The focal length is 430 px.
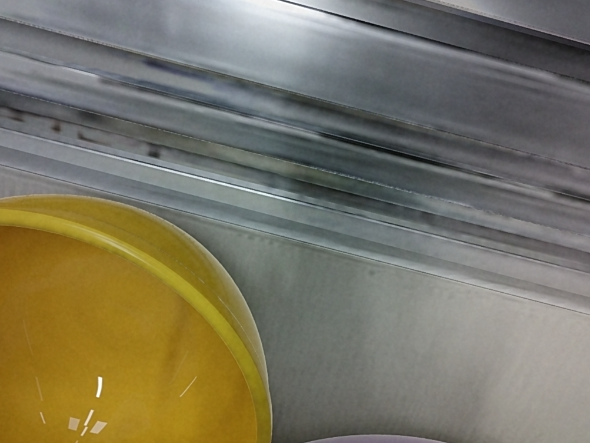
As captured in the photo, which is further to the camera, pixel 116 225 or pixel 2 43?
pixel 2 43

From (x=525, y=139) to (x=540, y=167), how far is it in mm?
17

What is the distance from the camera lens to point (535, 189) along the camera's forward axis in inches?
4.87

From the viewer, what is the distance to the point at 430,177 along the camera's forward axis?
0.124 metres

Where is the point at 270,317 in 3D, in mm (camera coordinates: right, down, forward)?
(-9, 36, 159)

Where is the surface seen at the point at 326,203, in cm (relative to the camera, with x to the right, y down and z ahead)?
(1.2, -0.7, 17.0)

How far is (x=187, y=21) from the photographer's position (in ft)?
0.365

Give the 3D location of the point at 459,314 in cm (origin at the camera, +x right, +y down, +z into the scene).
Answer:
(6.0, 3.4, 15.6)

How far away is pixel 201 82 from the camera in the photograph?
0.125 m

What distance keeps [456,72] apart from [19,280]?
0.151 metres

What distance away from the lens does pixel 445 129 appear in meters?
0.119

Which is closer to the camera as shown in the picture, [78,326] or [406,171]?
[406,171]

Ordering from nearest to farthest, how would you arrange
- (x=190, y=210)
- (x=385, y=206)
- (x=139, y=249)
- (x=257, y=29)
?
1. (x=139, y=249)
2. (x=257, y=29)
3. (x=190, y=210)
4. (x=385, y=206)

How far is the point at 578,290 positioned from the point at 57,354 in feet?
0.661

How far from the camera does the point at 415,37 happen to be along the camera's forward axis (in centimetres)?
11.1

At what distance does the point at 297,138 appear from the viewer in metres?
0.121

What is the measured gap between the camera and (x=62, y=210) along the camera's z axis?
89mm

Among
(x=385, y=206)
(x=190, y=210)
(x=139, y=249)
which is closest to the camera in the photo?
(x=139, y=249)

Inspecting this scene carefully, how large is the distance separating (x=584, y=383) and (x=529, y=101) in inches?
4.62

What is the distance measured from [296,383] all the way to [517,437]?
0.095 metres

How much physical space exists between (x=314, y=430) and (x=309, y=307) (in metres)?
0.060

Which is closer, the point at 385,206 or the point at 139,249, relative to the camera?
the point at 139,249

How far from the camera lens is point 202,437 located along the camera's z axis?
14.5 cm
